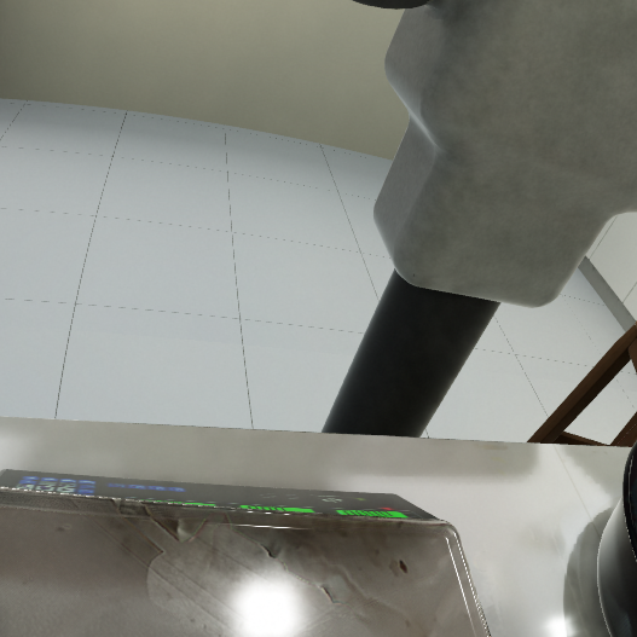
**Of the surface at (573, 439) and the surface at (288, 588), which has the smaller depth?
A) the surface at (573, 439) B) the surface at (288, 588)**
B

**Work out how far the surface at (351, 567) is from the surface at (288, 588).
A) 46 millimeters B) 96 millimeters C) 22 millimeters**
A

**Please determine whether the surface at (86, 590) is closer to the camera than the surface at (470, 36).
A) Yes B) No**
A

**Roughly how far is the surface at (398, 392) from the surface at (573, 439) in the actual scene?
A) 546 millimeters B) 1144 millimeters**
B

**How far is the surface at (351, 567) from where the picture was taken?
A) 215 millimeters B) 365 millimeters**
B

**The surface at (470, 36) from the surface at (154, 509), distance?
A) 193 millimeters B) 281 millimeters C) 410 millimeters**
C

